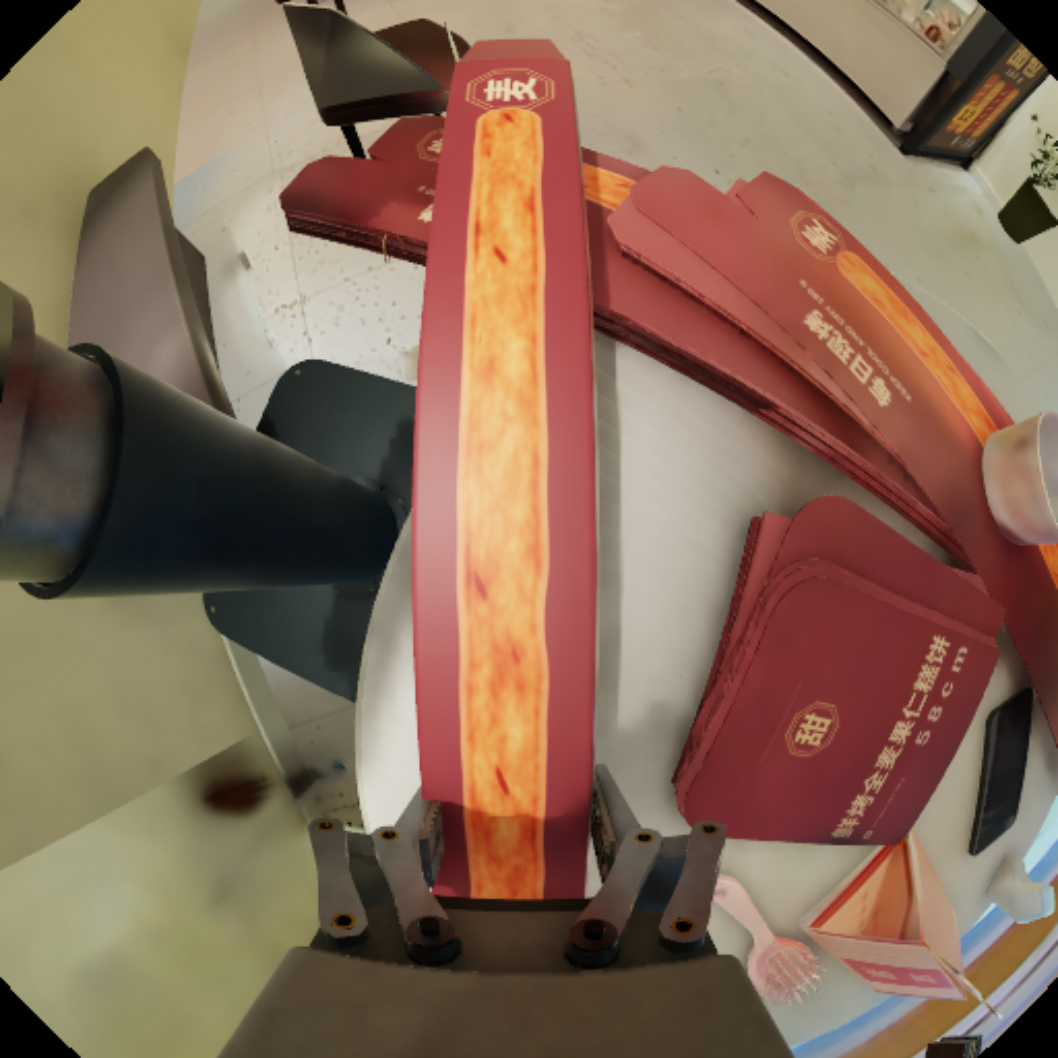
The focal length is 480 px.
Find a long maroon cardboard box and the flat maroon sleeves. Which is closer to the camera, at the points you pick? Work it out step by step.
Long maroon cardboard box: at (517, 747), depth ≈ 14.5 cm
Flat maroon sleeves: at (701, 747), depth ≈ 21.5 cm
Compare the depths: 14.5 < 21.5
Closer: long maroon cardboard box
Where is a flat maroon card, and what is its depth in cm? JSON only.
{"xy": [879, 726], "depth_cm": 20.6}
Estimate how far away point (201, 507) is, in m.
0.252
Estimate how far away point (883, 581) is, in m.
0.206
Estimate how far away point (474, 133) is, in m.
0.155
